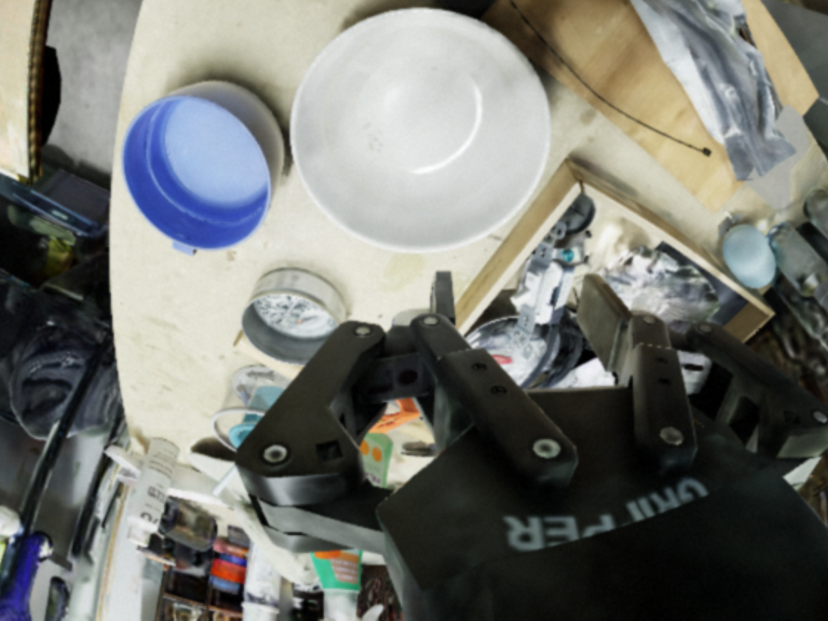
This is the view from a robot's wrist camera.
### In the gripper's own coordinates, how far up or down is the white bowl near (x=370, y=138) from its approach axis in inches? Just the number. Use signs: + is down.
-1.9

### What is the distance that the fingertips are from the plastic package near (x=679, y=25) in inches? Just the number.
7.0

### Is the grey bottle near (x=812, y=272) within a radius of 8 in around the gripper fingertips? Reply YES or NO.
NO

### up/down in my cam frame to face the blue bowl near (x=221, y=133)
up

